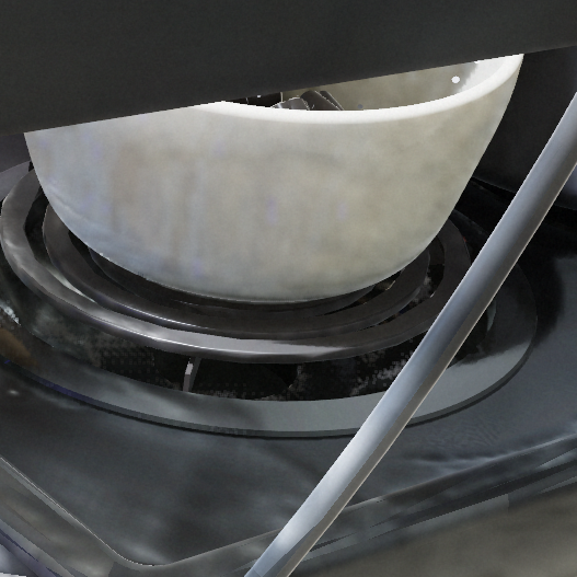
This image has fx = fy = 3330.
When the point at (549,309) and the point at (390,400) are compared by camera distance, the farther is the point at (549,309).
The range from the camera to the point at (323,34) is thirty-nine centimetres.
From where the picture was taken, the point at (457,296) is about thirty-nine centimetres away.
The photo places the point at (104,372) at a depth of ninety-six centimetres.
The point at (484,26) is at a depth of forty-one centimetres.
